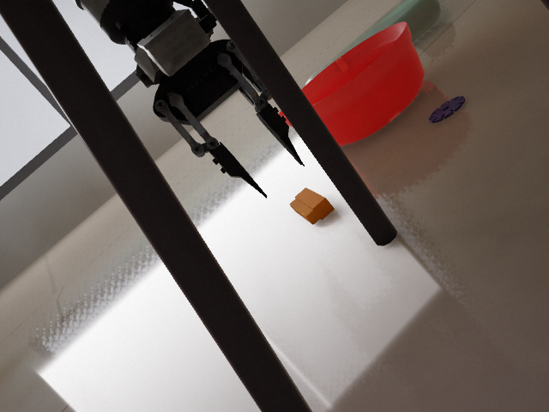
Operator: Which is closer to the camera if you compare the stool near (45,20) and the purple notched disc near (449,112)?
Robot: stool
Operator: Which is the more distant of point (371,130) and point (213,291)?
Robot: point (371,130)
Operator: i need the depth for point (223,327)
Use centimetres. A rough figure will do. Leave out the unit.
Robot: 19
Operator: What's the camera's distance to the orange narrow block near (307,206)? Use centimetres. A rough figure will do. Leave out the unit.
Robot: 46
